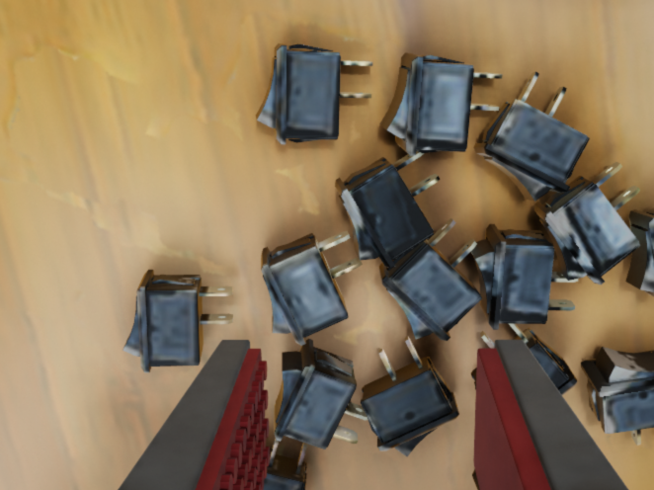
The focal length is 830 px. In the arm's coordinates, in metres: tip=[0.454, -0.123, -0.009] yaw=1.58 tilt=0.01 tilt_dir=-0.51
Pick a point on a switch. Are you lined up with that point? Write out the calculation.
Switch: pixel (544, 143)
Spot straight below the gripper: (373, 284)
Offset right in the picture ≈ 0.037 m
Offset up in the picture ≈ 0.037 m
Picture right, in the arm's axes = (cos(yaw), sin(yaw)) = (cos(1.58), sin(1.58)) = (-0.009, 1.000)
Picture up, in the arm's axes = (-sin(yaw), cos(yaw)) = (-1.000, -0.009)
Move = offset right · picture right + offset up · picture up = 0.037 · (-0.009, 1.000) + 0.037 · (-1.000, -0.009) = (-0.037, 0.037) m
Goal = tip + move = (0.454, -0.123) + (-0.037, 0.037) = (0.417, -0.086) m
Length of the move = √((-0.037)² + 0.037²) = 0.052 m
Lined up (within 0.02 m)? 0.052 ≥ 0.02, so no
